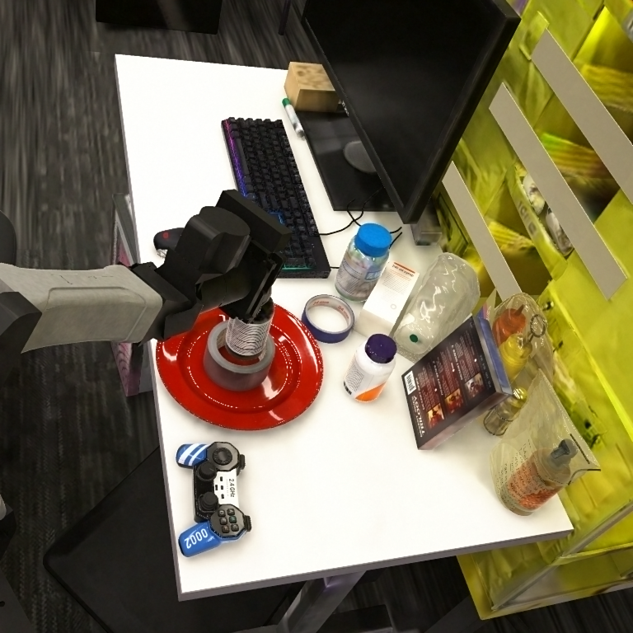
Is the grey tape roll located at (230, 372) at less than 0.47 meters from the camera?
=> Nope.
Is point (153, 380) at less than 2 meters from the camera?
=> Yep.
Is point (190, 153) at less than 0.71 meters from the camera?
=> Nope.
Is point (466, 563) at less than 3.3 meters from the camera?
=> Yep.
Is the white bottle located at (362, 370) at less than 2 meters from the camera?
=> Yep.
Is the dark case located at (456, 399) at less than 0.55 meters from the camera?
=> Nope.
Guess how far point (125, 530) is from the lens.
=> 1.63 meters.
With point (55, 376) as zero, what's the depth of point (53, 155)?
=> 0.53 meters.
